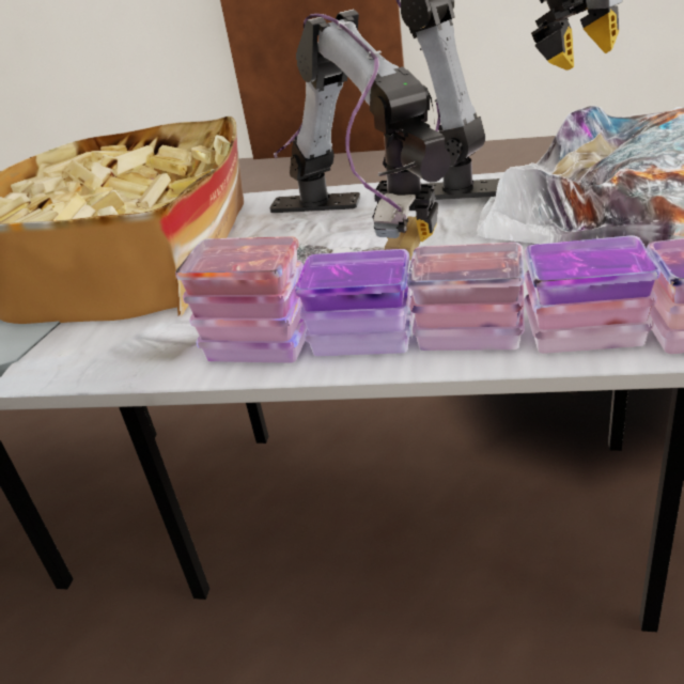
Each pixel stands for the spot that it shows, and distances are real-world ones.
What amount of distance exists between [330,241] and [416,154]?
0.382 meters

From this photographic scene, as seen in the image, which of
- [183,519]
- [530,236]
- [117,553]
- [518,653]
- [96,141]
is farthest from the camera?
[117,553]

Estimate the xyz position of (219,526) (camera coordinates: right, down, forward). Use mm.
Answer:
(-306, 462, 1810)

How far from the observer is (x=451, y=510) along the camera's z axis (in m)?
1.750

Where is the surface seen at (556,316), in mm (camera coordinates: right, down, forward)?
(300, -35, 1014)

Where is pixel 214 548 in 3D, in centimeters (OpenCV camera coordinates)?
(-30.9, 50.1, 175.1)

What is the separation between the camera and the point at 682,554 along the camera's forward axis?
155.9cm

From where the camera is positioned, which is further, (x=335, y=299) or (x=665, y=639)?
(x=665, y=639)

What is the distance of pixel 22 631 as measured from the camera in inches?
64.02

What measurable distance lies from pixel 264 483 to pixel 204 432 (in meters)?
0.312

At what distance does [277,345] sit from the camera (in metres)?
1.098

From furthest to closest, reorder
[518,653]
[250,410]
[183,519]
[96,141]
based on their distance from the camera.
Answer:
1. [250,410]
2. [96,141]
3. [183,519]
4. [518,653]

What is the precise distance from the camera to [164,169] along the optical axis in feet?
5.386

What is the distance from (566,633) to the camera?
144.3cm

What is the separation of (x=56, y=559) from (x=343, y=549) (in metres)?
0.663

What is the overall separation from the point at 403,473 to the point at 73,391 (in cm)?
97.6

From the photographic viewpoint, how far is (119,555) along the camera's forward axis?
1775 millimetres

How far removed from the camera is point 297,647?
1.499 meters

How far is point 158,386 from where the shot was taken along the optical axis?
44.02 inches

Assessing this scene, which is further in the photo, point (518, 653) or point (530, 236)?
point (518, 653)

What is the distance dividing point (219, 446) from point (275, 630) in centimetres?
64.9

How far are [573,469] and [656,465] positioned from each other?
19.9 centimetres

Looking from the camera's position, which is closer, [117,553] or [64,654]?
[64,654]
